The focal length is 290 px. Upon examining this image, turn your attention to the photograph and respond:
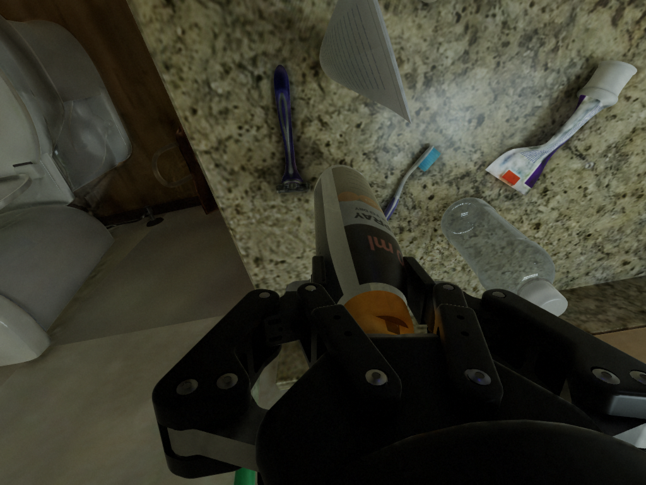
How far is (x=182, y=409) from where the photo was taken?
0.070 m

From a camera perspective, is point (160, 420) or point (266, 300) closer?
point (160, 420)

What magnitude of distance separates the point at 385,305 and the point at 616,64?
1.083 feet

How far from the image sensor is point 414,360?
8.8cm

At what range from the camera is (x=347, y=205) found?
0.193 metres

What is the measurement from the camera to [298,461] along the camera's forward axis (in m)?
0.060

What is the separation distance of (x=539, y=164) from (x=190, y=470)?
1.297 feet

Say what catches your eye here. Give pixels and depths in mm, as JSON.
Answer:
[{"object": "spray bottle", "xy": [376, 250], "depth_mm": 154}, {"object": "clear bottle", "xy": [504, 246], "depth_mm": 260}, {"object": "toothpaste tube", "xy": [523, 161], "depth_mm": 322}, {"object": "purple razor", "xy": [294, 175], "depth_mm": 316}, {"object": "toothbrush", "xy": [427, 156], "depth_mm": 314}]

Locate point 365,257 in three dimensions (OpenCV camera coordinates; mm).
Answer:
(22, 8, 148)

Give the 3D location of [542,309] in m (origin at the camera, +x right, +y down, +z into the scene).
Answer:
(0.083, 0.025, 0.111)

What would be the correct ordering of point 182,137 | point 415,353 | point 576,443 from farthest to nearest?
point 182,137 → point 415,353 → point 576,443

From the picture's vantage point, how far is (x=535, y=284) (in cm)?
23.7

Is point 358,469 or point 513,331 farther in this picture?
point 513,331

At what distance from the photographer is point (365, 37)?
0.408 ft

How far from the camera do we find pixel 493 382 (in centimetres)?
7.2

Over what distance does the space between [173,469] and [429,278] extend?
4.67 inches

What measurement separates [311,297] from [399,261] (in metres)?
0.064

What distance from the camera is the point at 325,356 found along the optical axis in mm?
90
